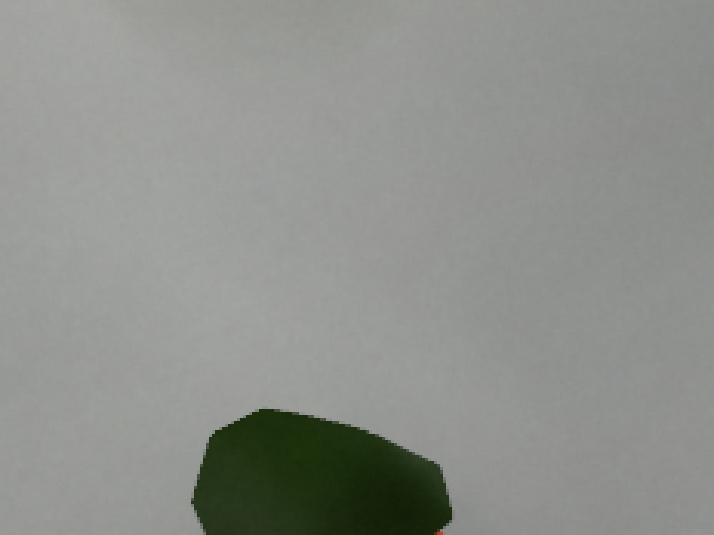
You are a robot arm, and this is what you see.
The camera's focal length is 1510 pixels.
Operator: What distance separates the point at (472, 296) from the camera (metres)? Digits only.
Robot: 0.289
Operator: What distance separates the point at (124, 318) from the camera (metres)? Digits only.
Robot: 0.292
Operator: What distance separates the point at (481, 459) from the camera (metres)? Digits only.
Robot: 0.265
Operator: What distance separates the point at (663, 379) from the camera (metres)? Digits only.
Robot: 0.273
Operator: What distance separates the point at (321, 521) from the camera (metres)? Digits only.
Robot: 0.187
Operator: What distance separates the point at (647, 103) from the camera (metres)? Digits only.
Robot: 0.319
